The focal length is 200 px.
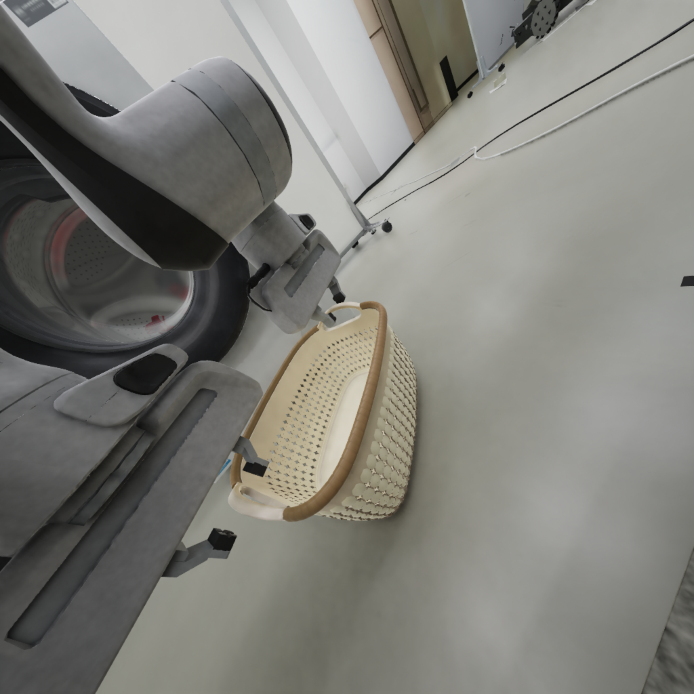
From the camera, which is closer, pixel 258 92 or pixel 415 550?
pixel 258 92

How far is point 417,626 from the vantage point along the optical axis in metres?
0.187

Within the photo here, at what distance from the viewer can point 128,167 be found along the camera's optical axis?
0.128m

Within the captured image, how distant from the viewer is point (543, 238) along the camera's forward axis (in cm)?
37.5

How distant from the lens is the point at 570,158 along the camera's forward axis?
46.9 cm

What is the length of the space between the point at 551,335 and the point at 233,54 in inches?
54.76

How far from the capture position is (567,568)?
0.157 m

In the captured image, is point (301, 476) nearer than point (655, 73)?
Yes

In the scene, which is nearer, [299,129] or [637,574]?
[637,574]

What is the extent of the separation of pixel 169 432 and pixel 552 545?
1.066 feet

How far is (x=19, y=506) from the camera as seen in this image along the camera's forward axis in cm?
9.6

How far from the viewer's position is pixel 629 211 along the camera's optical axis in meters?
0.301

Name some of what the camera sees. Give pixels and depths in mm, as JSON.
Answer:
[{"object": "cream basket", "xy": [371, 490], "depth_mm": 197}, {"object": "white cable", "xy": [566, 123], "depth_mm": 573}]

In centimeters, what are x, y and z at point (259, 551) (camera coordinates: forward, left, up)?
(35.1, 15.2, -35.5)

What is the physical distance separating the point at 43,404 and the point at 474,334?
44.9cm

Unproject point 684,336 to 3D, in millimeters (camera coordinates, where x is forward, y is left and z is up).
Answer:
(192, -321, 10)

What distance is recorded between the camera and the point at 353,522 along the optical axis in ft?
0.919

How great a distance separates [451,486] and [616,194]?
53.7 centimetres
